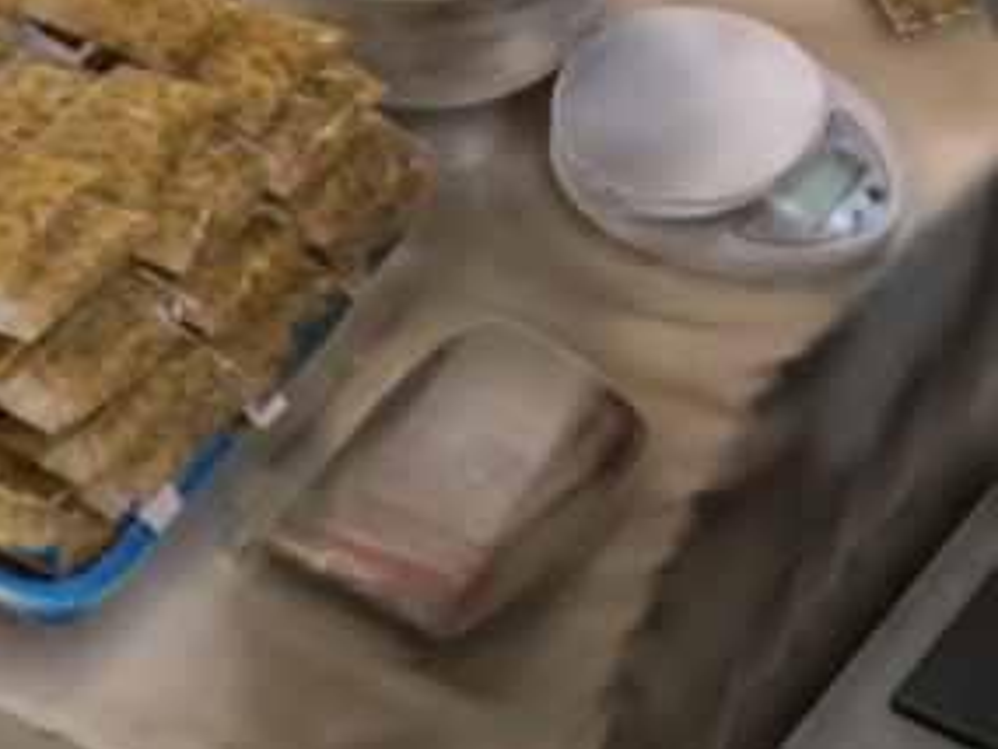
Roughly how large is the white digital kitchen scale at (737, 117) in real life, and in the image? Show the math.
True span: about 15.7 cm
Edges: (557, 87), (920, 208)
Span in pixels = sqrt((920 - 557)^2 + (208 - 87)^2) = 383 px
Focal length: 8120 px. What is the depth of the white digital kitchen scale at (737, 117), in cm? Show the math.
Distance = focal length * true span / span in pixels = 8120 * 15.7 / 383 = 332.9 cm
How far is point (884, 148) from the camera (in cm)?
328.5
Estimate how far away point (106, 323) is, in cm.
314.4
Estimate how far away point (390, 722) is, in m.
3.125
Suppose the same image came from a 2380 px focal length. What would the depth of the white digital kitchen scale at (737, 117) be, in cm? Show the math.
Distance = focal length * true span / span in pixels = 2380 * 15.7 / 383 = 97.6 cm
